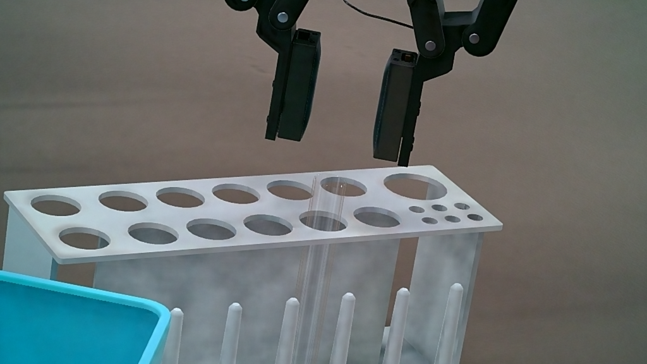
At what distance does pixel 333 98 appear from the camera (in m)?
1.518

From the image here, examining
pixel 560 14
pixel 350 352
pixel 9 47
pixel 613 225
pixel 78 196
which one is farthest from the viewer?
pixel 560 14

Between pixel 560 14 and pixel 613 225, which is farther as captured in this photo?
pixel 560 14

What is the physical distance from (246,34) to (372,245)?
48.1 cm

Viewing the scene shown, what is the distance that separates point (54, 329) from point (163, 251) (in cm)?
7.1

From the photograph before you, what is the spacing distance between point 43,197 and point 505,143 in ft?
1.545

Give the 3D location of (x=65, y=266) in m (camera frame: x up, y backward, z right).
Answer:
(-0.043, -1.241, -0.131)

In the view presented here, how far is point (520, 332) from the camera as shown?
4.103 feet

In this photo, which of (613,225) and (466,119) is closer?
(613,225)

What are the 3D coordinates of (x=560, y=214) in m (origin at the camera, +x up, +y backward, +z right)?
(-0.019, -1.401, 0.136)

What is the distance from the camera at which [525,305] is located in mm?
1281

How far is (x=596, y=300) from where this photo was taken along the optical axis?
130.0cm

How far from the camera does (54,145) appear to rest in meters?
1.384

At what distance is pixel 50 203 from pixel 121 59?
9.22 inches

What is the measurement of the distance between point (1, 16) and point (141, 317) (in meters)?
0.608

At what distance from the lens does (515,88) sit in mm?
1584

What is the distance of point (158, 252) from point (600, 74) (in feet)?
2.123

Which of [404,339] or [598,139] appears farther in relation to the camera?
[598,139]

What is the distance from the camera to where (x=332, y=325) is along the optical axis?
1.153 metres

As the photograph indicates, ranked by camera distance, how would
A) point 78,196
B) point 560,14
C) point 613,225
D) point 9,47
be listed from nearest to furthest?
point 78,196 → point 613,225 → point 9,47 → point 560,14

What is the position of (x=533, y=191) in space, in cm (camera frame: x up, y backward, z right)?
(-0.6, -142.7, 12.3)

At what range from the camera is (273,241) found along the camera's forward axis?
3.531 ft

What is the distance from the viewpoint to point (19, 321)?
100.2 cm
